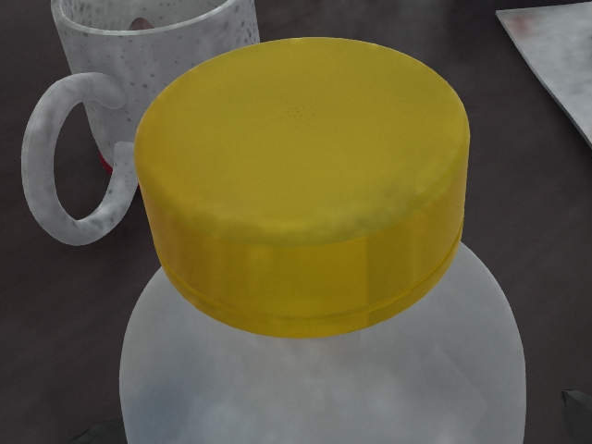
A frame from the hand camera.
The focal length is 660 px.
Measured point to point, the surface at (142, 65) and the surface at (210, 31) are 3.1 centimetres apart.
Measured point to point, the surface at (341, 204) and the surface at (178, 83) are 3.1 centimetres apart.
Measured point to point, the surface at (311, 199) and the surface at (247, 70) are 2.6 centimetres apart.
The depth of the surface at (178, 83) is 8.3 centimetres.
By my estimate, the surface at (311, 199) is 6.5 centimetres from the camera.
